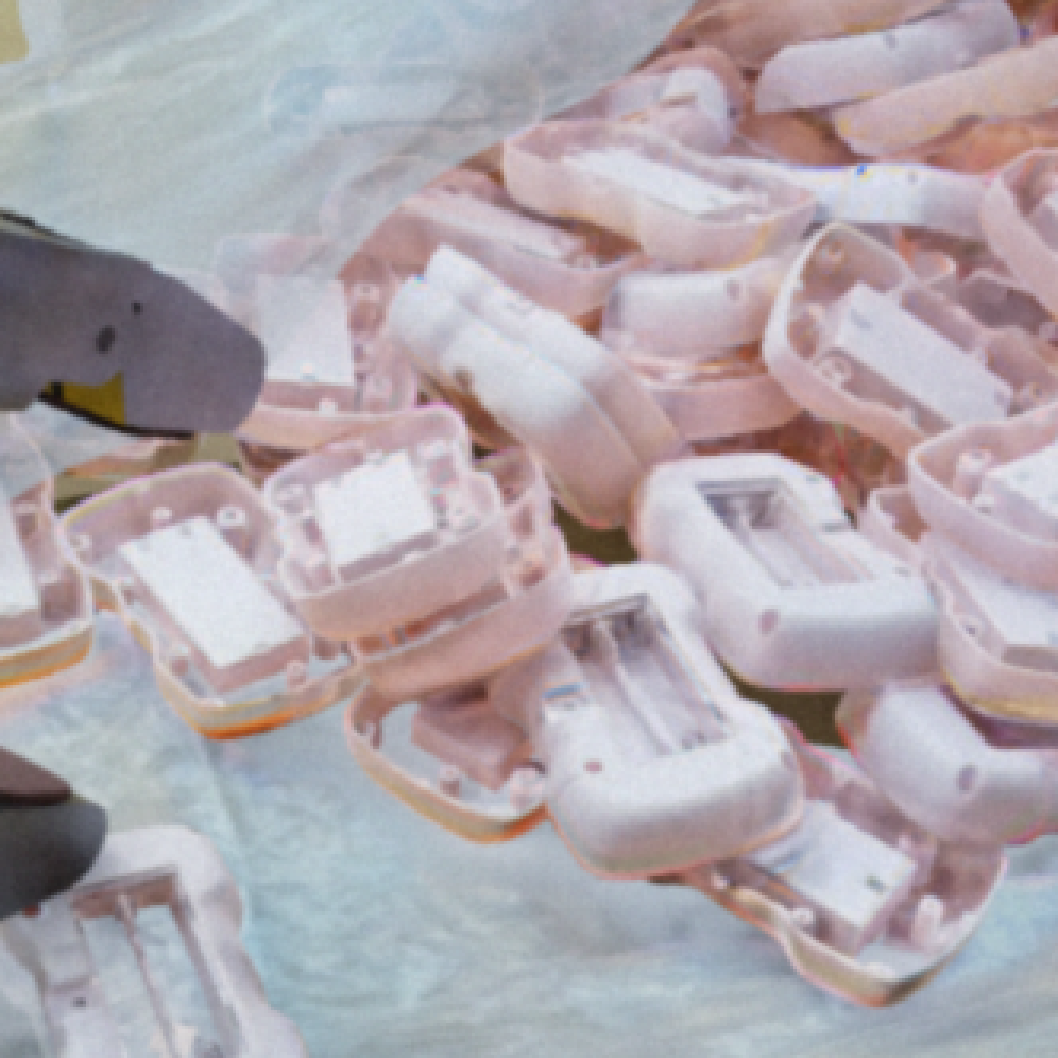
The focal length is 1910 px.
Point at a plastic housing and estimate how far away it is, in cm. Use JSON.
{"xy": [626, 664], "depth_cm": 45.8}
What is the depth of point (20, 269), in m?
0.312
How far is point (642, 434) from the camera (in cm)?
49.0
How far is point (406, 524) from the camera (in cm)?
45.8
